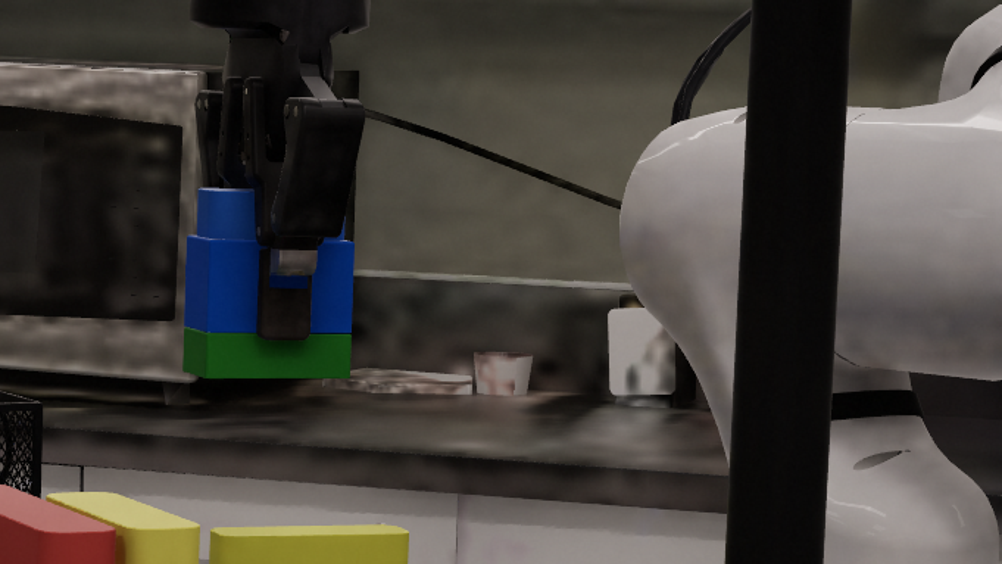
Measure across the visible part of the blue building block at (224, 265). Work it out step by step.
Real size ≈ 5.9 cm
Edges: (223, 332), (227, 188)
Size in pixels = √((227 - 223)² + (332 - 188)²) = 144 px
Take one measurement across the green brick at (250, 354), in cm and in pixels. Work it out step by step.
Real size ≈ 6.9 cm
Edges: (184, 352), (349, 358)
Size in pixels = √((349 - 184)² + (358 - 352)²) = 165 px
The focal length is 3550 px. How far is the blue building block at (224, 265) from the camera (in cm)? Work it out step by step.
Distance from the camera = focal length · real size / size in pixels = 3550 · 5.9 / 144 = 145.5 cm
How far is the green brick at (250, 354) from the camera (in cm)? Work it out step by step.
Distance from the camera = focal length · real size / size in pixels = 3550 · 6.9 / 165 = 148.5 cm
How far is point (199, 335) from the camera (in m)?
1.465
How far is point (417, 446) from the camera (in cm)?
343.9
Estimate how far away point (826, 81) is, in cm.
119.3
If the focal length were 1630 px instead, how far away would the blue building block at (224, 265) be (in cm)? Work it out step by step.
Distance from the camera = focal length · real size / size in pixels = 1630 · 5.9 / 144 = 66.8 cm
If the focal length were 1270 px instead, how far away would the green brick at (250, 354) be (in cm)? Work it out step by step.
Distance from the camera = focal length · real size / size in pixels = 1270 · 6.9 / 165 = 53.1 cm
